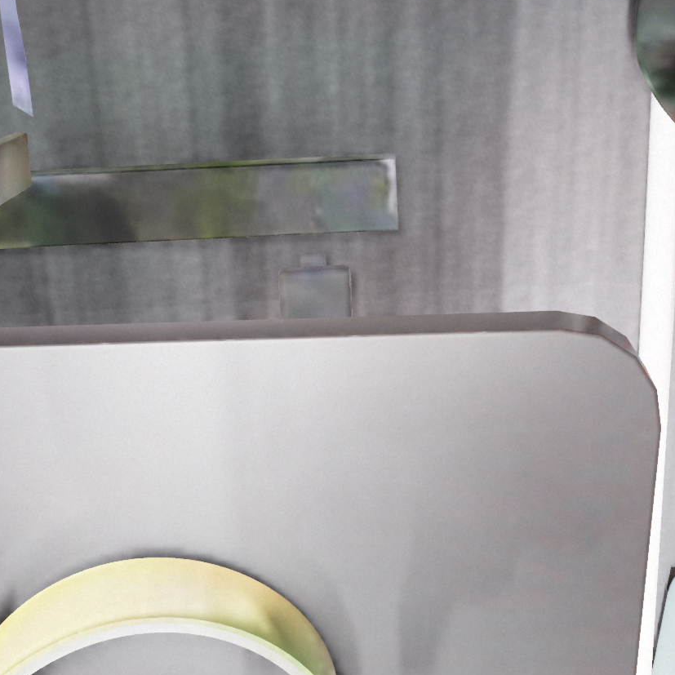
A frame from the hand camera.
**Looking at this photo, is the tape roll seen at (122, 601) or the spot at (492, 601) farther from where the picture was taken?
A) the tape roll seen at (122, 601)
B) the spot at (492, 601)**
B) the spot at (492, 601)

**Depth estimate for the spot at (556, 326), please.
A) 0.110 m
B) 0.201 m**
B) 0.201 m

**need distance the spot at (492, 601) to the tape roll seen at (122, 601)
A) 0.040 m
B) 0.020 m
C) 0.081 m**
C) 0.081 m

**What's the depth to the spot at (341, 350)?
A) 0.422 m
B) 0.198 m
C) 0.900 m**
B) 0.198 m

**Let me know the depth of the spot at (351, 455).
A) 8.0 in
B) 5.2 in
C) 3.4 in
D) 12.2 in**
A) 8.0 in

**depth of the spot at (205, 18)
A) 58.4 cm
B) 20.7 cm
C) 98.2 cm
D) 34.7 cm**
C) 98.2 cm

